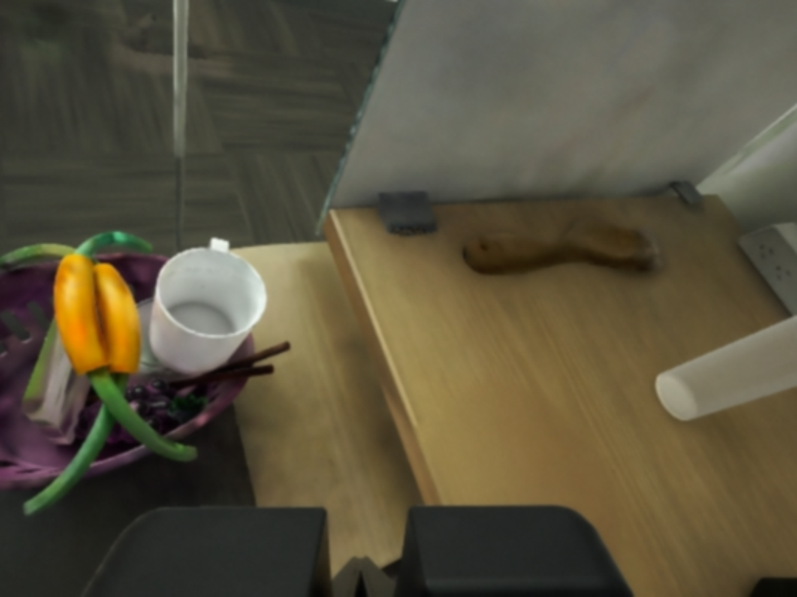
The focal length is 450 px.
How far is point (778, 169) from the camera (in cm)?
72.9
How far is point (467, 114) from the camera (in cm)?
38.4
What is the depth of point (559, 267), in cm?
50.0
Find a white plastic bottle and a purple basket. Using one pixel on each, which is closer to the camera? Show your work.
White plastic bottle: pixel (769, 373), depth ≈ 37.3 cm
Purple basket: pixel (97, 350), depth ≈ 24.9 cm
Compare the depths: 24.9 < 37.3
Answer: purple basket
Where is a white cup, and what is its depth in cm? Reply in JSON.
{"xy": [210, 301], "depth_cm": 36.9}
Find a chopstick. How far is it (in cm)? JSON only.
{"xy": [274, 350], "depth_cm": 35.0}
